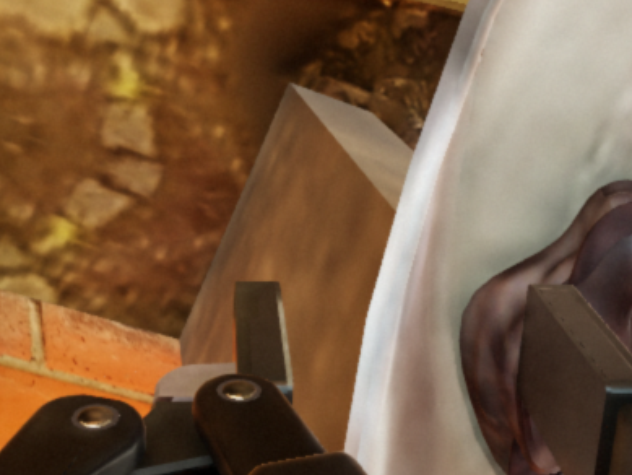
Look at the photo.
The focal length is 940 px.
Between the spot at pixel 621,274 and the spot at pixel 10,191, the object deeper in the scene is the spot at pixel 10,191.
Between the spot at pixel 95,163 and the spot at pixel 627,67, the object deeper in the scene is the spot at pixel 95,163.
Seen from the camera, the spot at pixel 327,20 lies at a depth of 45.0 in.
